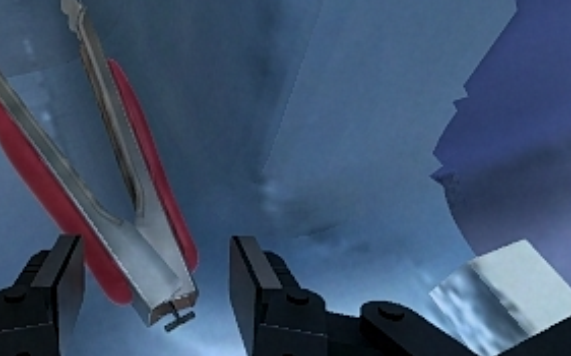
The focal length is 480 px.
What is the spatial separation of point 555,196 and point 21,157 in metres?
0.244

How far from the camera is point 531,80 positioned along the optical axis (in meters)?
0.224

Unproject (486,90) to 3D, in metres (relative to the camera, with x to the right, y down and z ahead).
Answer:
(0.071, -0.035, 0.209)

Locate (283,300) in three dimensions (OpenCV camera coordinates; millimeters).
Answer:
(-3, 27, 115)

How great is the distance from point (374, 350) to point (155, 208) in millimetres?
87

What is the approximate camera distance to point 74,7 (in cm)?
23.4

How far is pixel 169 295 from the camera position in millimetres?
151

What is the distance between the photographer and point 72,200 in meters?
0.157

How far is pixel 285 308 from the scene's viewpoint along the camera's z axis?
11.1cm

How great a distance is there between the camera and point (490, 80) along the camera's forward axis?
0.667 feet

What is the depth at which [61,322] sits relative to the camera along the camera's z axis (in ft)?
0.374

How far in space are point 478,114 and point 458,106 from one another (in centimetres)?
2.2

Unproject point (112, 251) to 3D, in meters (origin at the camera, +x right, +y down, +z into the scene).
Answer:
(-0.058, 0.024, 0.152)

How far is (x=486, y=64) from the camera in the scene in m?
0.190

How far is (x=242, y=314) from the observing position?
0.137m
